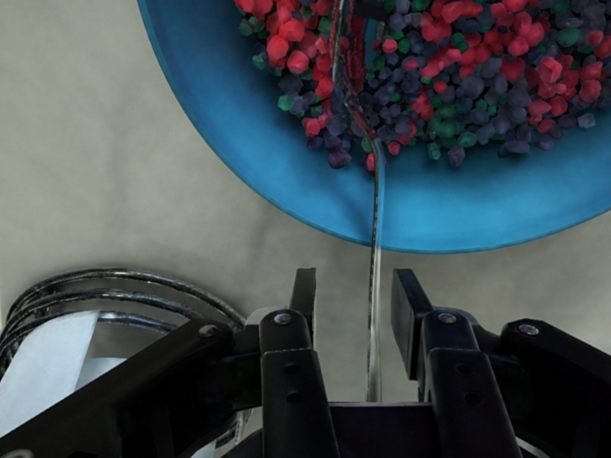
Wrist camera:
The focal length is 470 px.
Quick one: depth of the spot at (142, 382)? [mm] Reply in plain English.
That's 95 millimetres.
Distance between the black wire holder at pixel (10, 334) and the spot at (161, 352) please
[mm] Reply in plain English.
I'd say 203 millimetres.
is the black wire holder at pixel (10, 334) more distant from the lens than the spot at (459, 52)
yes
